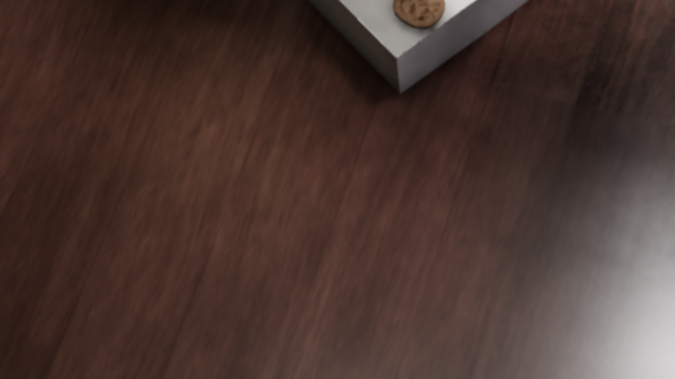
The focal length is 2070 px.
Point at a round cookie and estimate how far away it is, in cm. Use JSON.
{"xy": [421, 5], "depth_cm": 144.6}
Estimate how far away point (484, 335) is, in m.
1.32
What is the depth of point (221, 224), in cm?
137.8
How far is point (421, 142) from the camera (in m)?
1.40
